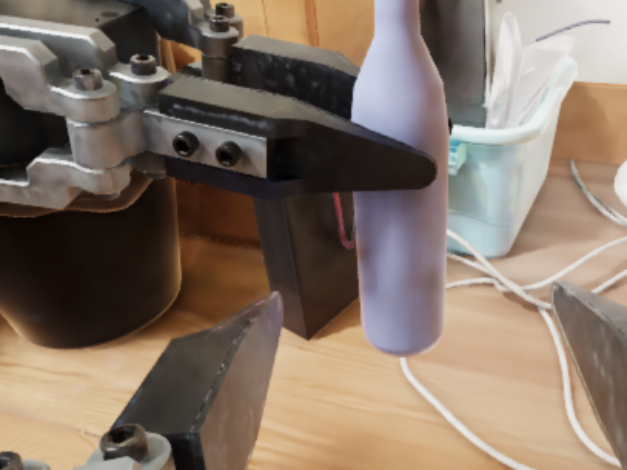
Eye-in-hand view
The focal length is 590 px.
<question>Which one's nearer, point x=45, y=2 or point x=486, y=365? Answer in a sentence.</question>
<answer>In the depth comparison of point x=45, y=2 and point x=486, y=365, the closer one is point x=45, y=2.</answer>
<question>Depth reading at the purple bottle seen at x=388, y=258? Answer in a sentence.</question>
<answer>Relative to the camera, the purple bottle seen at x=388, y=258 sits at a depth of 146 millimetres.</answer>
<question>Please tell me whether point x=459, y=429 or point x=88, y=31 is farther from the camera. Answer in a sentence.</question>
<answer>Between point x=459, y=429 and point x=88, y=31, the one lying at greater depth is point x=459, y=429.</answer>
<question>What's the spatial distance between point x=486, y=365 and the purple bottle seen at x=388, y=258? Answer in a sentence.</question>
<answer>The straight-line distance between point x=486, y=365 and the purple bottle seen at x=388, y=258 is 472 millimetres.</answer>
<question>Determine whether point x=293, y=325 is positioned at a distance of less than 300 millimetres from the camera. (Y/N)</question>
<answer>N</answer>
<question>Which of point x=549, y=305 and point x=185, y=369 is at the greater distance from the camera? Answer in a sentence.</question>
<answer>Given point x=549, y=305 and point x=185, y=369, the farther one from the lens is point x=549, y=305.</answer>
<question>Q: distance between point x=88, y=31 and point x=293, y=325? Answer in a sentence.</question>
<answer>The distance from point x=88, y=31 to point x=293, y=325 is 528 millimetres.</answer>
